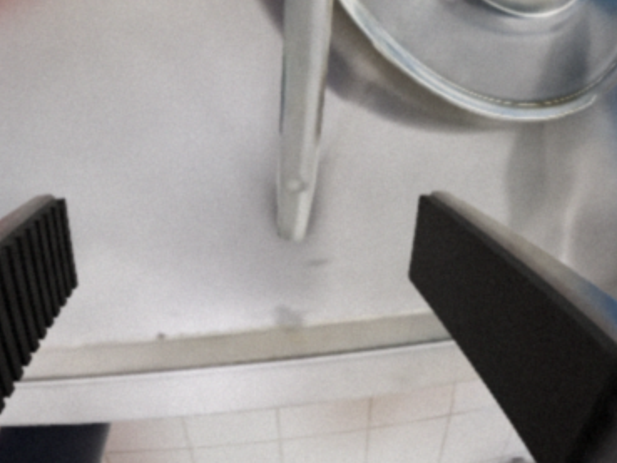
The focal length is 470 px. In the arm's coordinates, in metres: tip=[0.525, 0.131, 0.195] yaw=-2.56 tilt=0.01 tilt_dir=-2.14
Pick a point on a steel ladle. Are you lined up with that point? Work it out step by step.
Steel ladle: at (301, 39)
Spot straight below the gripper: (234, 137)
Error right in the image ≈ 0.024 m
Error up in the image ≈ 0.049 m
Image right, in the arm's axes = (cos(yaw), sin(yaw)) = (cos(-2.56), sin(-2.56)) = (-0.836, -0.549)
Image up, in the arm's axes = (-sin(yaw), cos(yaw)) = (0.549, -0.836)
Move = error right × image right + error up × image up = 0.024 × (-0.836, -0.549) + 0.049 × (0.549, -0.836) = (0.007, -0.054) m
Goal = tip + move = (0.525, 0.131) + (0.007, -0.054) = (0.532, 0.077) m
Distance to move = √(0.007² + (-0.054)²) = 0.054 m
Lined up (within 0.02 m)? 0.054 ≥ 0.02, so no
